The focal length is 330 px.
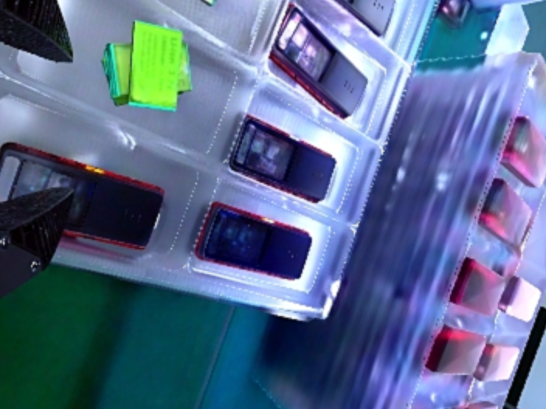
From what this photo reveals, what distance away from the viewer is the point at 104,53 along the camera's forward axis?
0.667 feet

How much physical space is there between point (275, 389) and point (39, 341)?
311 millimetres

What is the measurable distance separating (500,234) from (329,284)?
0.615 ft

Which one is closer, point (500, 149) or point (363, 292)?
point (500, 149)

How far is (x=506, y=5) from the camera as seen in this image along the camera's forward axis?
2.086 ft

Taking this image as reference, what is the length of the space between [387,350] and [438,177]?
19.4 centimetres

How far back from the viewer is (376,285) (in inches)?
16.73

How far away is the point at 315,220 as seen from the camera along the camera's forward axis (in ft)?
1.208

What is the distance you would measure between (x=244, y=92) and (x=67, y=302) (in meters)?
0.256

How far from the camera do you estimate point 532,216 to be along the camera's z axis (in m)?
0.505

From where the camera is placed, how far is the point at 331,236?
387 mm

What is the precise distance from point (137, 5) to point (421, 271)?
0.372 metres

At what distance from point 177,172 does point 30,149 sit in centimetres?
11.1

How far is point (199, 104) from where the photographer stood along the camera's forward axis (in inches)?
10.33

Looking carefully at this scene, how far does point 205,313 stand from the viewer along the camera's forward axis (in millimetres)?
412

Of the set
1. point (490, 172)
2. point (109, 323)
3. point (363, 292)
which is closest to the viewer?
point (109, 323)

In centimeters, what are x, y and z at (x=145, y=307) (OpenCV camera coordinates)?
(-14.4, 11.2, 35.0)

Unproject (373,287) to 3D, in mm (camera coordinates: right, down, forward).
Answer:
(104, 92, 427)

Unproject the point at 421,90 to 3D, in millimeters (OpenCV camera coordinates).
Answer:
(169, -142, 442)

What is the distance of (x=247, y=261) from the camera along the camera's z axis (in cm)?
31.5

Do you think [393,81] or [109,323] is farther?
[393,81]

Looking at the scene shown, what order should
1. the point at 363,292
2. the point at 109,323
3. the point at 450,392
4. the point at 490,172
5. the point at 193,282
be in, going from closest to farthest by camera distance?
the point at 193,282 → the point at 109,323 → the point at 490,172 → the point at 363,292 → the point at 450,392

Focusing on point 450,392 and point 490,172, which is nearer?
point 490,172
